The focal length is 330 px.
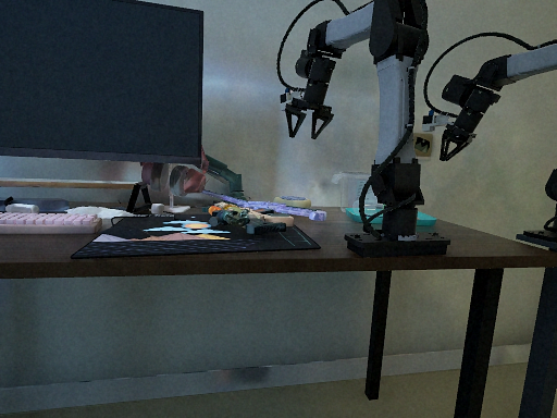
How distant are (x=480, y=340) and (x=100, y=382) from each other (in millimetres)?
1215

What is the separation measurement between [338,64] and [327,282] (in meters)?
0.81

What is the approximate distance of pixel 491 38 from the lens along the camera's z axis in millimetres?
1263

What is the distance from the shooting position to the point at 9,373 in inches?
43.45

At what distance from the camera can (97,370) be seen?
1162 millimetres

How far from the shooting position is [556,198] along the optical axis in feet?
2.42

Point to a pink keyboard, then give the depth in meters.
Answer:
(88, 225), 0.649 meters

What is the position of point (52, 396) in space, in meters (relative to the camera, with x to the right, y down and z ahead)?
(-0.786, 0.654, 1.137)

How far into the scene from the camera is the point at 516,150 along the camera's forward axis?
1.37 m

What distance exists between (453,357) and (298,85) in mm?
1349

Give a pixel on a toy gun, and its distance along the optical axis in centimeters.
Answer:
[261, 220], 72.4 centimeters

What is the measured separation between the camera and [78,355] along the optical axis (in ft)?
3.74

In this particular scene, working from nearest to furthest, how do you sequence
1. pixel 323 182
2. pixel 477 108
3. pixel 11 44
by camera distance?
pixel 11 44 → pixel 477 108 → pixel 323 182

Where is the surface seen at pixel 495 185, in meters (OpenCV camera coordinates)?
(0.914, -0.098, 1.374)

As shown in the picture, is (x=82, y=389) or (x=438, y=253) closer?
(x=438, y=253)

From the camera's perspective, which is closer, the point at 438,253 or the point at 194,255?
the point at 194,255

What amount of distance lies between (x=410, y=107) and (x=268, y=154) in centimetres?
63.0

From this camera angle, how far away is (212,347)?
1.24m

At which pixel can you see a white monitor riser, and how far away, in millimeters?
(134, 185), 846 millimeters

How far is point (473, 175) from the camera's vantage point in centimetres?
134.5
